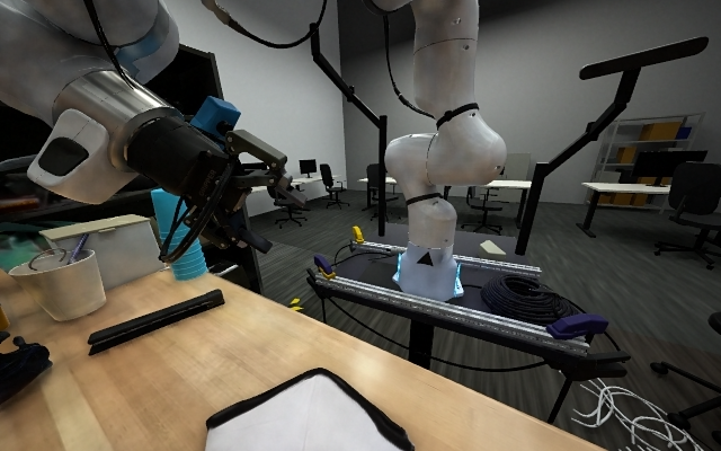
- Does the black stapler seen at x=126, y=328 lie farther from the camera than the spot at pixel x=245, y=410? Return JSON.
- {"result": true}
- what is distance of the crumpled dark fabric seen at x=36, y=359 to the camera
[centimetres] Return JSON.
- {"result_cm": 31.0}
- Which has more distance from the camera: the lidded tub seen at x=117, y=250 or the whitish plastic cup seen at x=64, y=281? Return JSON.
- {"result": "lidded tub"}
